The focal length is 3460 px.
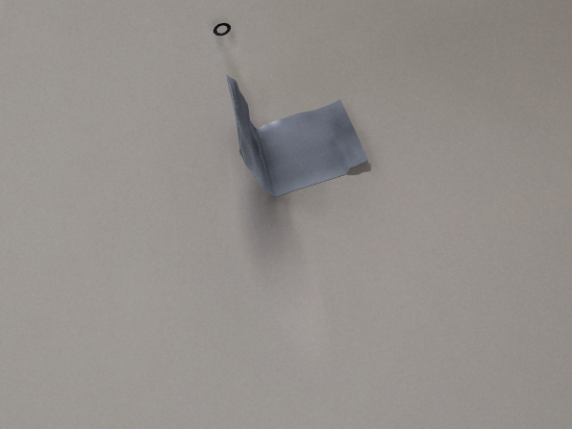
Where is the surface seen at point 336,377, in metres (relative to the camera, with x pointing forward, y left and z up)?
(1.042, -0.015, -0.049)

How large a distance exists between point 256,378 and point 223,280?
48mm

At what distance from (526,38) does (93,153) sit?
0.485 ft

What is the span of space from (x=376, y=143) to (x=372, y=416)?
0.12 meters

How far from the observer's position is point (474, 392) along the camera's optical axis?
1023 mm

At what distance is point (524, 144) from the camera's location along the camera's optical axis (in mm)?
1099

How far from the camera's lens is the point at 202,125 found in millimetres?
1144

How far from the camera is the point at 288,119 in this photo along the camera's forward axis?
3.720ft

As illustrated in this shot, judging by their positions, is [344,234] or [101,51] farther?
[101,51]

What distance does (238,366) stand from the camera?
105.5 cm

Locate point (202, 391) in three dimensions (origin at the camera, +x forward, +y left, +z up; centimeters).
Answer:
(105.1, 2.5, -5.4)

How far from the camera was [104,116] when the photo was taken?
116.0 cm

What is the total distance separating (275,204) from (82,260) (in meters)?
0.07

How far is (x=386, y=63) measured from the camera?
3.756ft

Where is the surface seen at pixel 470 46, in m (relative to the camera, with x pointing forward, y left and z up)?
(1.141, -0.061, 0.055)

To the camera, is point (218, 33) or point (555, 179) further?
point (218, 33)

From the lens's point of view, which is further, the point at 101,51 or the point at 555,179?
the point at 101,51

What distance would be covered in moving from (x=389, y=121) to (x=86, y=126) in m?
0.11

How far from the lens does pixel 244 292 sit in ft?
3.54

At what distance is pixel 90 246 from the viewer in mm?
1113

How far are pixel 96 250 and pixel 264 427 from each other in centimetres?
10.8
